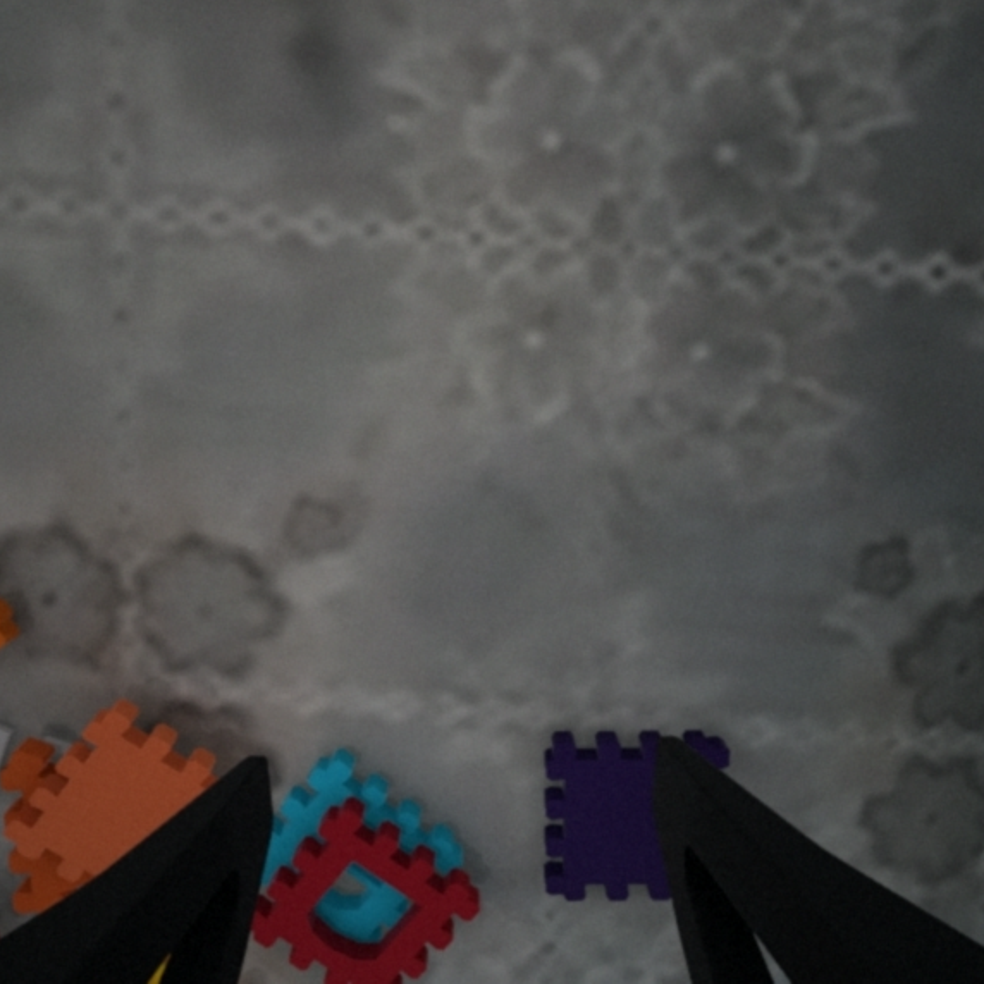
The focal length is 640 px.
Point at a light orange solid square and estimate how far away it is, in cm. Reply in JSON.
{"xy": [105, 826], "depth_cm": 15.8}
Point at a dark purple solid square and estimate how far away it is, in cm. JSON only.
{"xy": [596, 842], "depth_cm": 16.6}
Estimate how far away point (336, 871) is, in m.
0.16
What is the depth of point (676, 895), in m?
0.09
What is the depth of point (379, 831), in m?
0.16
